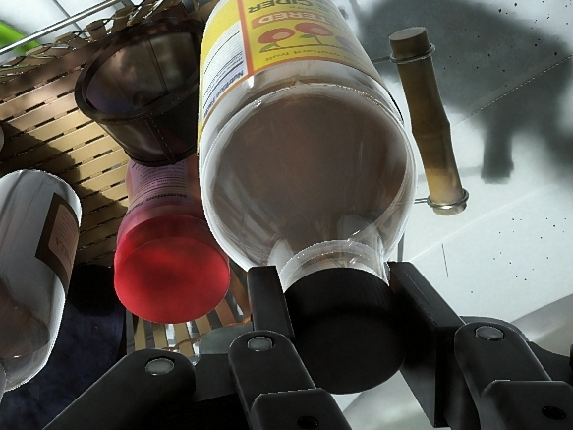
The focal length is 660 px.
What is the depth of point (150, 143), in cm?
39.2
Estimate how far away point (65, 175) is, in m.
0.484
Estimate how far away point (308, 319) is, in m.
0.143
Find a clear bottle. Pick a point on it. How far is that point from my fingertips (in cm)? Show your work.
Where the fingertips would meet: pixel (330, 299), depth ~ 16.6 cm
Clear bottle: pixel (343, 147), depth ~ 17.0 cm
Forward = object depth - fingertip depth = 17.0 - 16.6 = 0.4 cm
Right of the fingertips ~ 0.4 cm
Down from the fingertips ~ -3.8 cm
Straight-line distance = sqrt(forward**2 + right**2 + down**2) = sqrt(0.4**2 + 0.4**2 + (-3.8)**2) = 3.8 cm
